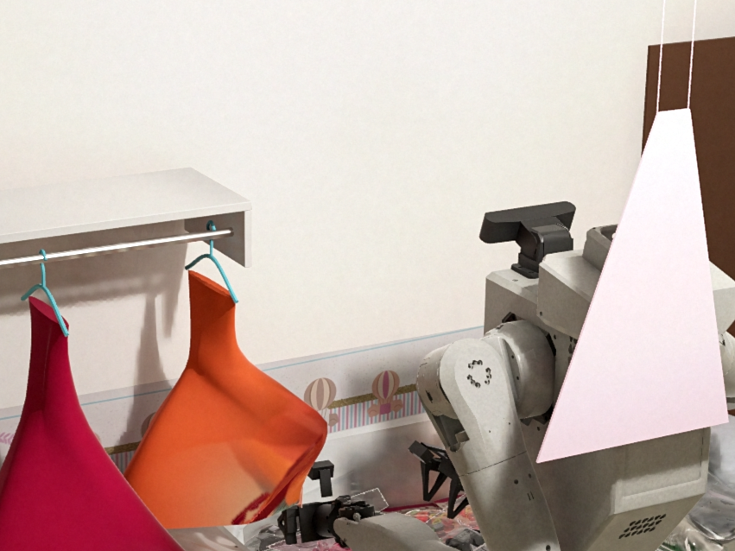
I'm wondering how far pixel (549, 348) is from the grey plastic bag @ (715, 519). A rough figure will do. Tell me briefly. Approximately 0.8 metres.
Is the grey plastic bag @ (715, 519) set back farther from the camera than pixel (712, 401)? Write 1 for yes and 0 for no. 1
What's the range from the camera to pixel (0, 41)? A rough figure will do. Tell me briefly. I'd say 3.4 metres.
Find the depth of pixel (583, 457). A rough figure will do. Tell me briefly. Estimated at 3.2 metres.
